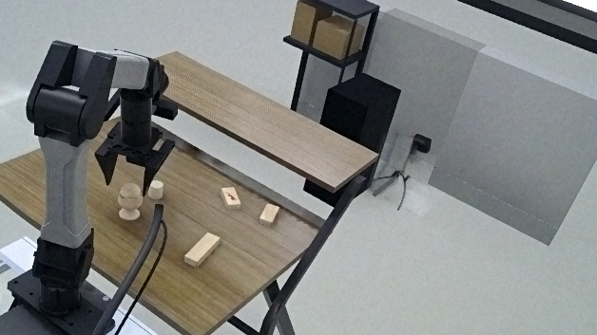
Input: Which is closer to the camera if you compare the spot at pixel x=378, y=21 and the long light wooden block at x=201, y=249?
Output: the long light wooden block at x=201, y=249
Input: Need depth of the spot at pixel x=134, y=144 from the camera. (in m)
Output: about 1.24 meters
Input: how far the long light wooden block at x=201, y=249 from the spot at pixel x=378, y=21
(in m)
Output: about 1.90 meters
